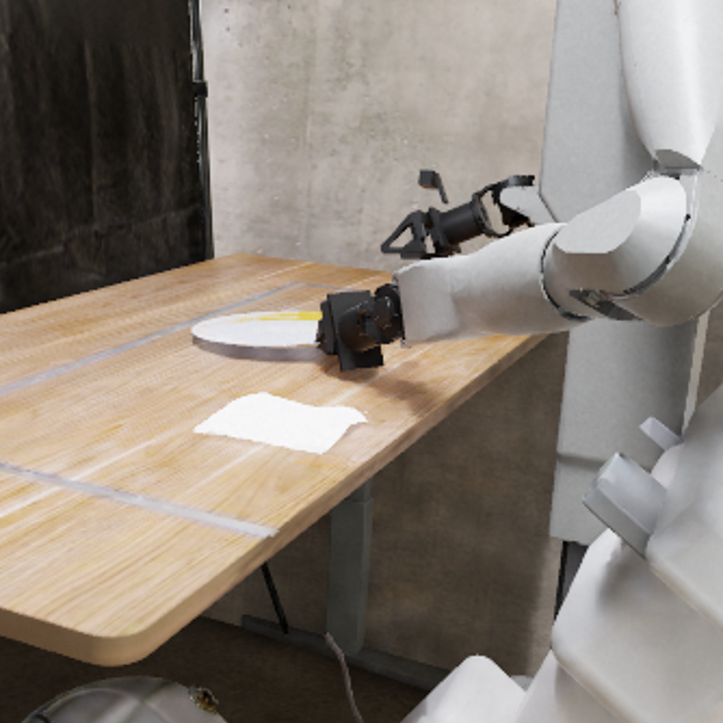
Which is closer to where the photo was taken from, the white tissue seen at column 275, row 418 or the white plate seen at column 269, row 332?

Going with the white tissue.

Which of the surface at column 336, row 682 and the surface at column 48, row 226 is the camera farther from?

The farther one is the surface at column 336, row 682.

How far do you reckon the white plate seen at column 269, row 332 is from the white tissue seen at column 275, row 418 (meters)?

~0.43 m

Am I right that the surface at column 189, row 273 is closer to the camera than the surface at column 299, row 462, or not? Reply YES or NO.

NO

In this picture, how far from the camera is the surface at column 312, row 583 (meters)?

About 2.43 m.

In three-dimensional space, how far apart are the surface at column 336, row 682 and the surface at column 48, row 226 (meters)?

About 1.16 m apart.

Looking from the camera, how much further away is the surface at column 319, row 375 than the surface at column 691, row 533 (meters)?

0.38 m.

